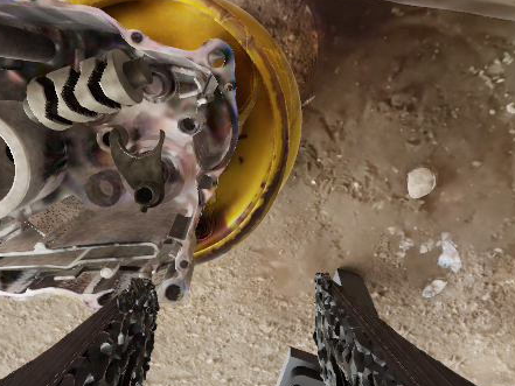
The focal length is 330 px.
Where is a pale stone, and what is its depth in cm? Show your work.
Location: (422, 181)
Edges: (421, 167), (421, 197)
Size in the image = 197 - 167 = 30 px
True size: about 4.2 cm
Distance from the camera = focal length * true size / size in the image = 330 * 4.2 / 30 = 46.2 cm
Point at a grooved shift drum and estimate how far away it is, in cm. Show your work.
Location: (124, 86)
Edges: (24, 111), (149, 68)
Size in the image = sqrt((149 - 24)^2 + (111 - 68)^2) = 132 px
True size: about 8.4 cm
Distance from the camera = focal length * true size / size in the image = 330 * 8.4 / 132 = 21.0 cm
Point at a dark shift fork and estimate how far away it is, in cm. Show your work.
Location: (148, 173)
Edges: (118, 170), (163, 171)
Size in the image = sqrt((163 - 118)^2 + (171 - 170)^2) = 45 px
True size: about 3.2 cm
Distance from the camera = focal length * true size / size in the image = 330 * 3.2 / 45 = 23.5 cm
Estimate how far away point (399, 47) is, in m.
0.464
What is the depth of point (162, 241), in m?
0.210
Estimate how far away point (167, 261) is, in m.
0.217
